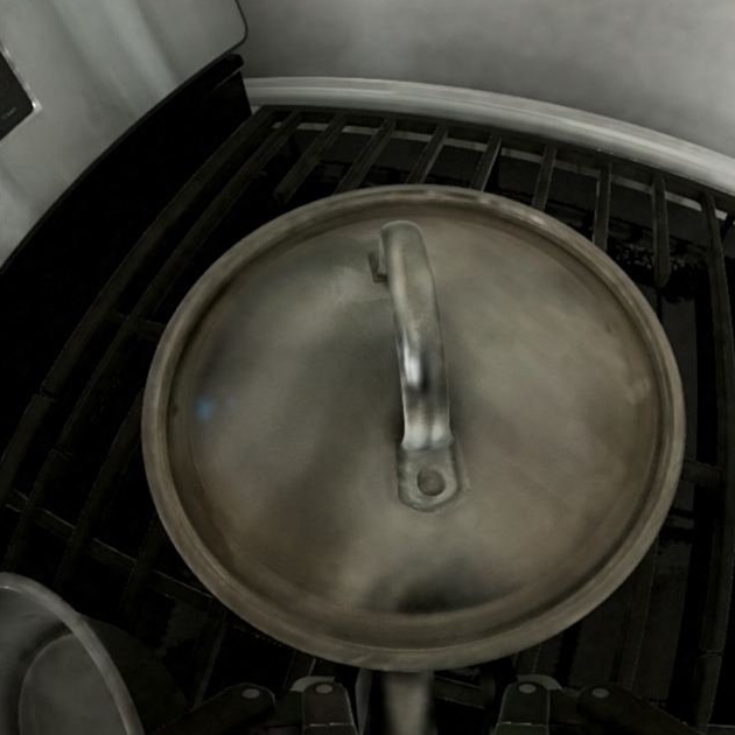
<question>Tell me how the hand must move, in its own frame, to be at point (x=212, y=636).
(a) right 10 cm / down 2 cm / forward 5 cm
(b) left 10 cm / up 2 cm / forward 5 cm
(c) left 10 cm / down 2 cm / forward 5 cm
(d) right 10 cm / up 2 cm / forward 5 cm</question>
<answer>c</answer>
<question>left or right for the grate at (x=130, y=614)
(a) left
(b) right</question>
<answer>a</answer>
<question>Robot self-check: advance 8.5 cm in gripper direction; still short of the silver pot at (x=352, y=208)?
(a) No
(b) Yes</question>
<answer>a</answer>
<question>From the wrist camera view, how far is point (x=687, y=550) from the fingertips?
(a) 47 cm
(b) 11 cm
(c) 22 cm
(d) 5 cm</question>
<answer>c</answer>
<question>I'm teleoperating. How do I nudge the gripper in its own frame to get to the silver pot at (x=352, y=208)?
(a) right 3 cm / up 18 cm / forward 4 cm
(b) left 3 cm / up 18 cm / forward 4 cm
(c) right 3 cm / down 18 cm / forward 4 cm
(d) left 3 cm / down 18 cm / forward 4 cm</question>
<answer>b</answer>
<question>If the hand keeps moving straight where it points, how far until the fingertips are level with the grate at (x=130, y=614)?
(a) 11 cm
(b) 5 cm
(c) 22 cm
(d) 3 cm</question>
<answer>b</answer>
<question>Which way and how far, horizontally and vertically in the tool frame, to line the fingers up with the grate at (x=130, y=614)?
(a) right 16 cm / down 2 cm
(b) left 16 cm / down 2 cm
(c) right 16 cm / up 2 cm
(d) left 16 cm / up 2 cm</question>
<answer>b</answer>
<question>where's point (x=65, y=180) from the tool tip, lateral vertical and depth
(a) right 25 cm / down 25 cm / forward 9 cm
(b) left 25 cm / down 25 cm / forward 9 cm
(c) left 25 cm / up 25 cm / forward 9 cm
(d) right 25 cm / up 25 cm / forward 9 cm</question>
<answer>c</answer>
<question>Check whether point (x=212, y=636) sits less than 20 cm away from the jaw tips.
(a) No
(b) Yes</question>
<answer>b</answer>
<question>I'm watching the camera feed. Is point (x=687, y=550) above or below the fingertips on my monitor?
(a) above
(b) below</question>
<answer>a</answer>
